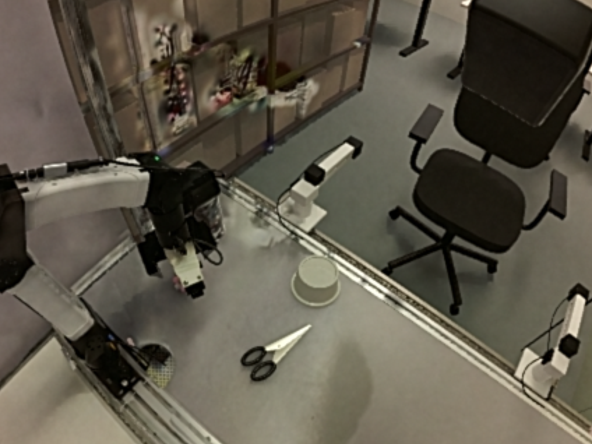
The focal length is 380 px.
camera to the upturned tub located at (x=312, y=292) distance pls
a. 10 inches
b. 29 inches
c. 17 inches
b. 29 inches

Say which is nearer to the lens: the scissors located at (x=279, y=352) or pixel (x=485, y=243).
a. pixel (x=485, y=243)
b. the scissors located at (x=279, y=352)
b. the scissors located at (x=279, y=352)

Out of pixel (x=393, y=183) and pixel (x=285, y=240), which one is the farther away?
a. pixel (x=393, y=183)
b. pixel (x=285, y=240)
a. pixel (x=393, y=183)

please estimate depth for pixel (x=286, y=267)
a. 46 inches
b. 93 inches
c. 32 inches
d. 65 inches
c. 32 inches

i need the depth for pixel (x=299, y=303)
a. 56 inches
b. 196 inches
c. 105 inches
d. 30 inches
d. 30 inches

